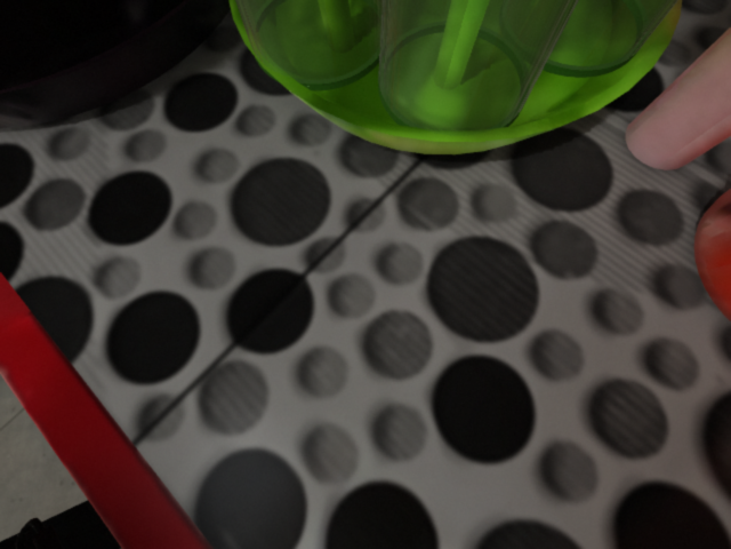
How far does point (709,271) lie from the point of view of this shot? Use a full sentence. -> Measured from the camera, point (709,271) is 12.0 cm away.
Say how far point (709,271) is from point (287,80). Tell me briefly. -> Straight-line distance, point (709,271) to point (287,80): 18.0 cm.
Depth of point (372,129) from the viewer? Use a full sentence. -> The distance from the camera to point (372,129) is 11.7 cm.
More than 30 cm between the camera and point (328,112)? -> no
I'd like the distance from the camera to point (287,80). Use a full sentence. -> The distance from the camera to point (287,80) is 12.5 cm.
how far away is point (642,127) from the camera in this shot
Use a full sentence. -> Point (642,127) lies at roughly 13.5 cm from the camera.
